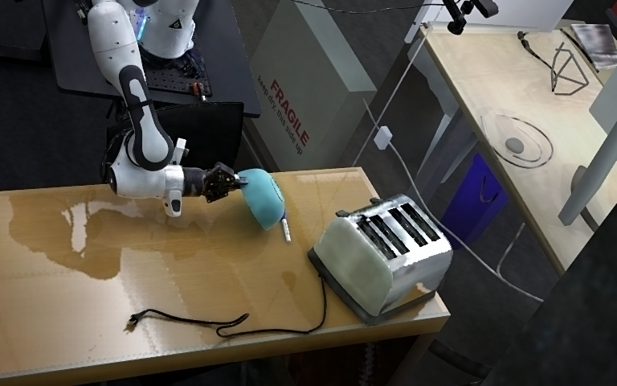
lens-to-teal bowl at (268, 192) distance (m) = 3.90
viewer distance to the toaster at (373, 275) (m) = 3.85
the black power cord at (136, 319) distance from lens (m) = 3.58
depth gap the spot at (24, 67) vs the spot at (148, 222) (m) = 1.47
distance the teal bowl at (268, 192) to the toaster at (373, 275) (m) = 0.35
